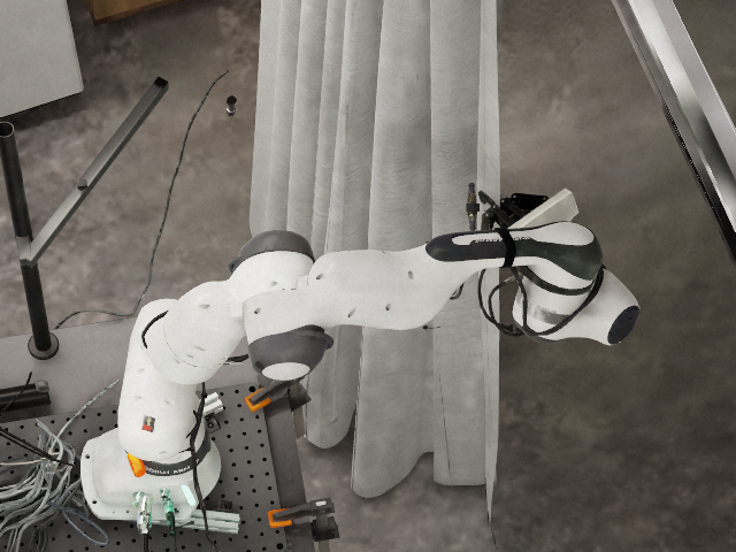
how far the spot at pixel [539, 229] from the spot at pixel [268, 33]
I need it in metres.

1.16 m

Guess how far the spot at pixel [268, 33] is from the lens. I need it in metres.

5.22 m

Please determine how far apart the spot at pixel [312, 227] and the spot at pixel [519, 140] are. I need it in metres.

1.03 m

Give me the range from the camera to the spot at pixel [211, 239]. I need it in metres.

6.04 m

